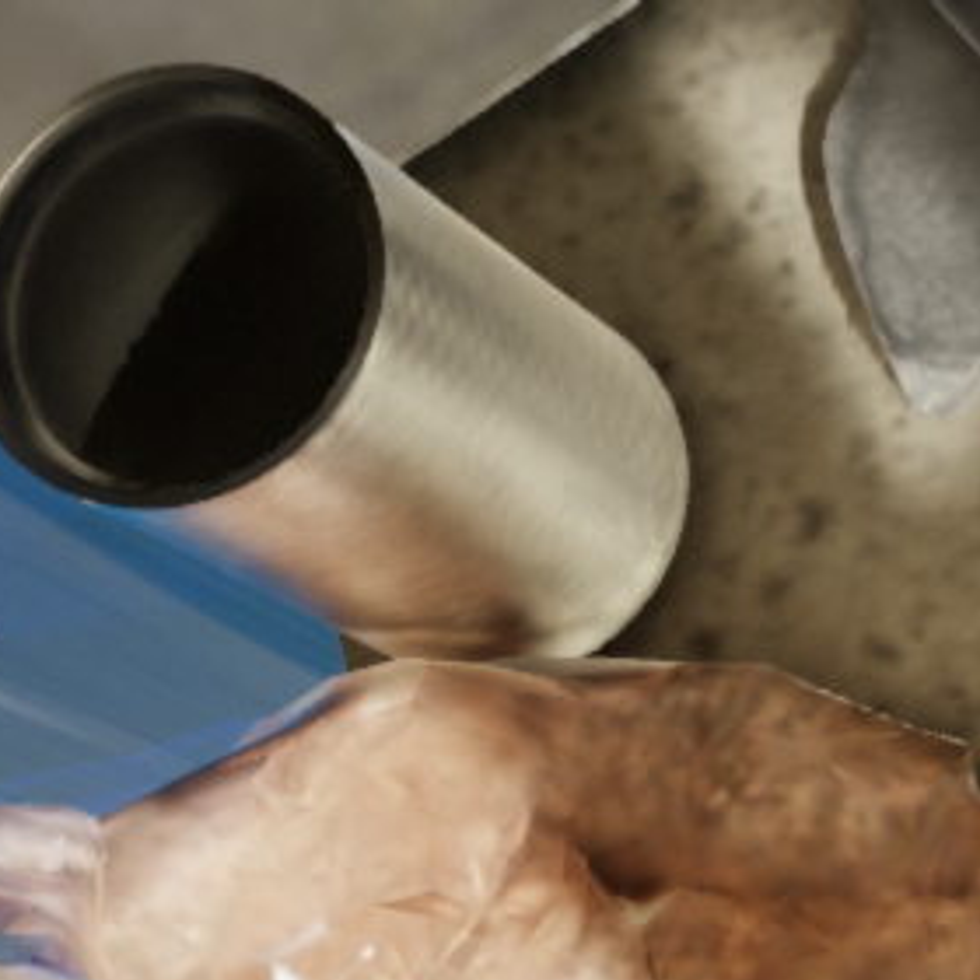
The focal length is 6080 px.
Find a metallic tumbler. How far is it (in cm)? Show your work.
Position in the image: (176, 323)
Opposite edges: (225, 573), (421, 186)
Size in the image = √((421 - 225)² + (573 - 186)²) = 434 px
Actual size ≈ 7.9 cm
Distance = focal length × actual size / size in the image = 6080 × 7.9 / 434 = 110.7 cm
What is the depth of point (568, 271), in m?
1.220
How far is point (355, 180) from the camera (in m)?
1.030
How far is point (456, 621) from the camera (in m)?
1.149
